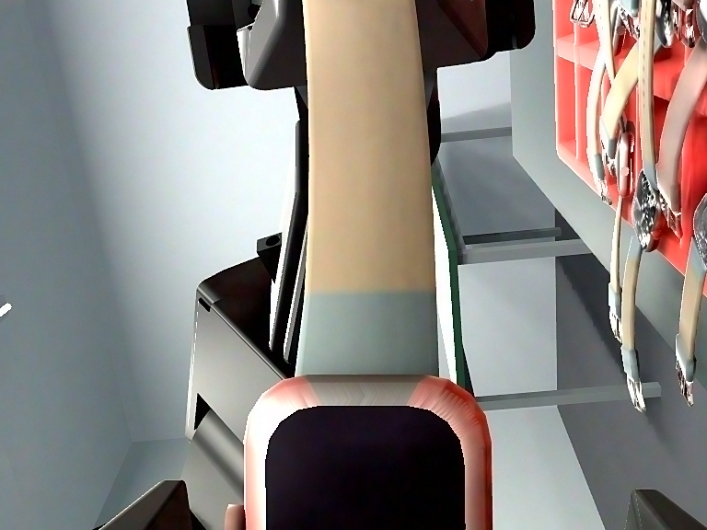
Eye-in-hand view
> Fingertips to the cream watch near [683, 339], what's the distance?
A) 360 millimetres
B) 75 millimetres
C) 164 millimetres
A
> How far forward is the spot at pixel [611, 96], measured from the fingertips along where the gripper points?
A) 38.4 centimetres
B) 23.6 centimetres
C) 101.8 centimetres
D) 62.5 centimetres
A
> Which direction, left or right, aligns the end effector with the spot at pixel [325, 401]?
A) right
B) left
B
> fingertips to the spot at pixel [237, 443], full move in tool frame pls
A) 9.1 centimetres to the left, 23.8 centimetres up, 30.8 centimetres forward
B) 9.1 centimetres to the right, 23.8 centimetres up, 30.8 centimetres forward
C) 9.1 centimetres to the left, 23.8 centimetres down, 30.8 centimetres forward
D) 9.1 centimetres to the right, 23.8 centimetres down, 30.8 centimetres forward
C
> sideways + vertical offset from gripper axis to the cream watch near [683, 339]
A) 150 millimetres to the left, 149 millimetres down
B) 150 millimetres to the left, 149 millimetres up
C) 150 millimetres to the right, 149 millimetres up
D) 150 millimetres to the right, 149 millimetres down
D
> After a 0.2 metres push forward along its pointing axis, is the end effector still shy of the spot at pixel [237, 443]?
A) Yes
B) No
A
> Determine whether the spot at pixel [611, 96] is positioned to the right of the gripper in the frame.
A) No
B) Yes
B
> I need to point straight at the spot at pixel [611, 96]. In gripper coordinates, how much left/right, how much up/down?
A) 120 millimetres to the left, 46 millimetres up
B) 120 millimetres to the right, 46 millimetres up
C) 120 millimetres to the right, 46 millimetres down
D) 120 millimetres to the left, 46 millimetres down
C
